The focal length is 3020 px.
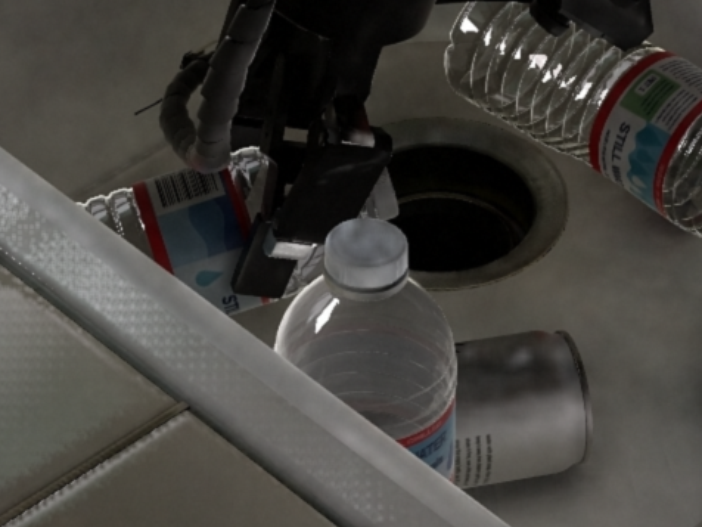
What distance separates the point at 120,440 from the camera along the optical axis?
0.871 m

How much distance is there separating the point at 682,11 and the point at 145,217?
0.274m

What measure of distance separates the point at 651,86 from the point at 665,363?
0.400ft

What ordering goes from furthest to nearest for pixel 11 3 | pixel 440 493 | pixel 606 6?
1. pixel 11 3
2. pixel 606 6
3. pixel 440 493

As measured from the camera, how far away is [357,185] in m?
1.150

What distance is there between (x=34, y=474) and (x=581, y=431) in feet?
1.198

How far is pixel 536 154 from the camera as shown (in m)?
1.367

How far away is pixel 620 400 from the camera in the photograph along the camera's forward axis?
4.071ft

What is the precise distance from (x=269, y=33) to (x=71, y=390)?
33.1 centimetres

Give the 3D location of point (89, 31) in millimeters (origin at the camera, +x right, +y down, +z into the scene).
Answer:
(-113, -100, 1301)

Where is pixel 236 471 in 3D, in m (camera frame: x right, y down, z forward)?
(-0.033, 0.059, 0.860)

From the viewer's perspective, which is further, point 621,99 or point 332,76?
point 621,99

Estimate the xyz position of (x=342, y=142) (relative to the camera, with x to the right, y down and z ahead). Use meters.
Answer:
(-0.003, -0.045, 1.134)

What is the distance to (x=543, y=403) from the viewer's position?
3.838 feet

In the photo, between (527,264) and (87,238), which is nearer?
(87,238)

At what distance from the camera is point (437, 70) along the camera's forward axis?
1.403 m

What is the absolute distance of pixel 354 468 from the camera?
860 millimetres

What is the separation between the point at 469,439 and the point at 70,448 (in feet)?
1.060

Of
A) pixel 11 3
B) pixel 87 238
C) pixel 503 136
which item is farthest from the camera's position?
pixel 503 136

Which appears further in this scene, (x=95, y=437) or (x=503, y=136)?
(x=503, y=136)

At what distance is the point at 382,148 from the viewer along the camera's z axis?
44.86 inches

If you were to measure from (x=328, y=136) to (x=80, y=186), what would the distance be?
233 millimetres

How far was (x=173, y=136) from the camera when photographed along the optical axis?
1.159 metres
